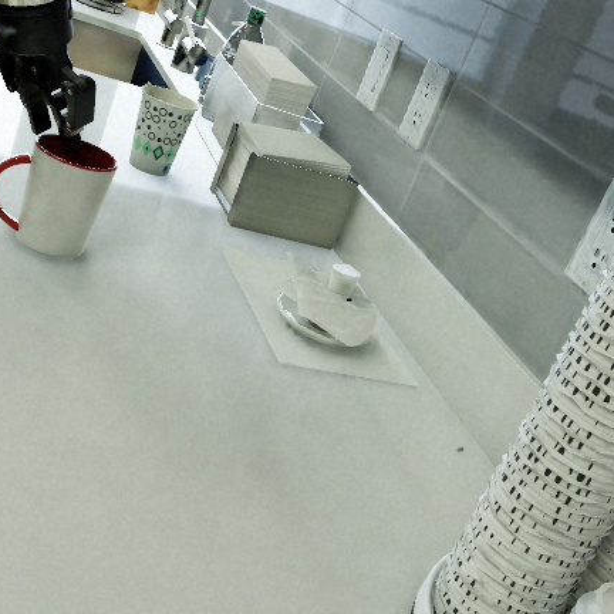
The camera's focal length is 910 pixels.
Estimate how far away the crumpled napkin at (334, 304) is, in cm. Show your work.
Physical size ~ 10.8 cm
Edge pixels: (294, 278), (373, 329)
Size in the image = sqrt((373 - 294)**2 + (329 - 278)**2) = 94 px
Depth = focal length * physical size / size in the image = 910 * 10.8 / 94 = 104.6 cm
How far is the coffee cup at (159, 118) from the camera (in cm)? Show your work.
Physical size ~ 13.4 cm
Edge pixels: (136, 169), (173, 91)
Size in the image = sqrt((173 - 136)**2 + (169 - 91)**2) = 86 px
Depth = focal length * physical size / size in the image = 910 * 13.4 / 86 = 141.8 cm
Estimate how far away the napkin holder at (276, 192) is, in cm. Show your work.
Physical size ~ 20.8 cm
Edge pixels: (217, 167), (343, 221)
Size in the image = sqrt((343 - 217)**2 + (221 - 167)**2) = 137 px
Depth = focal length * physical size / size in the image = 910 * 20.8 / 137 = 138.2 cm
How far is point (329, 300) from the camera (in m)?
1.034
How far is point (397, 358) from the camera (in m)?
1.100
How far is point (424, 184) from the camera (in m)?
1.204
